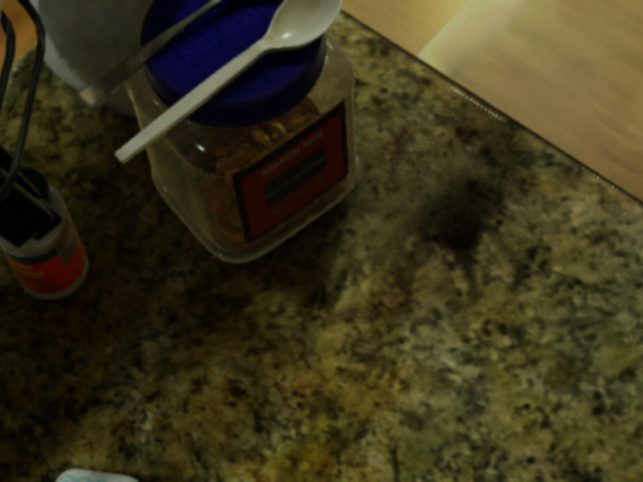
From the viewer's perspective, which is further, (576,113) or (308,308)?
(576,113)

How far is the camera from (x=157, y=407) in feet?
2.882

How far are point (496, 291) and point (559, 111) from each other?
0.775 feet

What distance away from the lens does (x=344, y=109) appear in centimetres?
85.6

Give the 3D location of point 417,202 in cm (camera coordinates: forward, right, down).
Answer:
(94.7, 6.9, -2.7)

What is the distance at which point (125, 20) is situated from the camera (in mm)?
886

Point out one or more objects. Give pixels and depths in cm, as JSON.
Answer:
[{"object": "white spoon", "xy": [295, 15], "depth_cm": 81.0}]

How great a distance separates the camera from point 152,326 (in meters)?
0.909

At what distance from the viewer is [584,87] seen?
109.4 centimetres

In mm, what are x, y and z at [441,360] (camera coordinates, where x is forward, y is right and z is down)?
(885, 80, 80)

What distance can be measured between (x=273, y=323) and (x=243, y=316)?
22 millimetres

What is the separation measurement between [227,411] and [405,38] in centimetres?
40.5

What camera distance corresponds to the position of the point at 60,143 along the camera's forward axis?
987 mm

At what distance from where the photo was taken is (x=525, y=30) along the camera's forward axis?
112.7cm

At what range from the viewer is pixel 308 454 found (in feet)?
2.812

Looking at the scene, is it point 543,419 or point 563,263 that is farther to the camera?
point 563,263

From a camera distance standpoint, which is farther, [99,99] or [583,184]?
[583,184]

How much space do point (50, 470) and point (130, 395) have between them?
0.234ft
